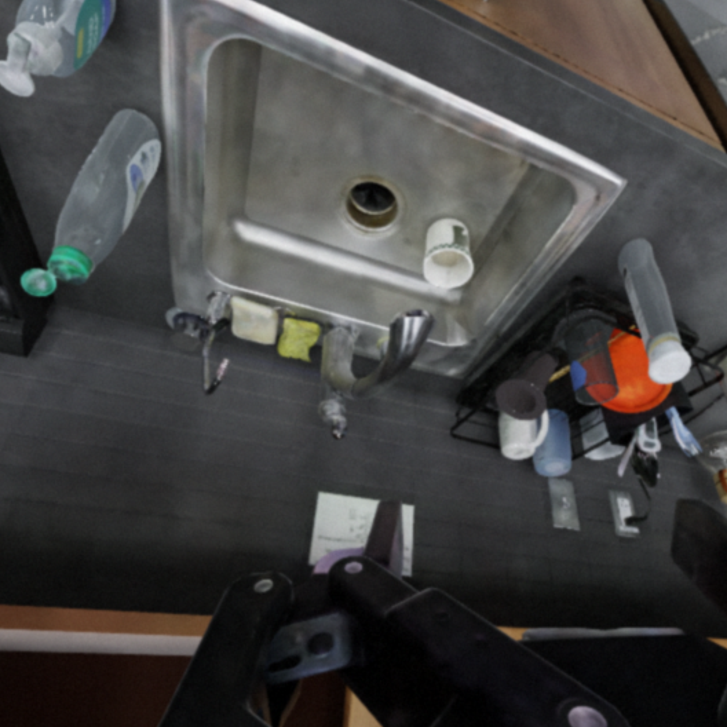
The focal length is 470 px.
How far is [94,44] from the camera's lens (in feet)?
1.667

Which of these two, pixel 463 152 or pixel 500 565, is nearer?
pixel 463 152

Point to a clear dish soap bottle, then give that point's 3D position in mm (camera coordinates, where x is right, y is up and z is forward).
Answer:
[127, 167], at (-237, 197, 556)

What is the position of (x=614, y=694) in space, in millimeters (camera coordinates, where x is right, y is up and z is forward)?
(39, -52, 64)

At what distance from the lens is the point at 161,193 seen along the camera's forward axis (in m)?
0.700

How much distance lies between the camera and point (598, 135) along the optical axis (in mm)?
562

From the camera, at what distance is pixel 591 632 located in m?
0.079

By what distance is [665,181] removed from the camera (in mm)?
593

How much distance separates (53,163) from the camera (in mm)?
684

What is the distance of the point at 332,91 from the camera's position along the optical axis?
27.26 inches

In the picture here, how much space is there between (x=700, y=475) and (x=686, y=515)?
128.5 centimetres

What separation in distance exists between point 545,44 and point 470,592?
838 millimetres

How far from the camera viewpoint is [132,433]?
0.807 m

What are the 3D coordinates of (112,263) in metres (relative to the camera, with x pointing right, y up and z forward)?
(-0.376, 0.145, 0.812)

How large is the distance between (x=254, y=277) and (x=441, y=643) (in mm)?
819

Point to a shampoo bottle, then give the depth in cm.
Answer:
[650, 310], 58.9 cm

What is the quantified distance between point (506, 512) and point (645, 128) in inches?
26.57

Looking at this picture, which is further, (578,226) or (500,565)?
(500,565)

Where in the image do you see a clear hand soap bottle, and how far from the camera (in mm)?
(50, 2), 445 mm
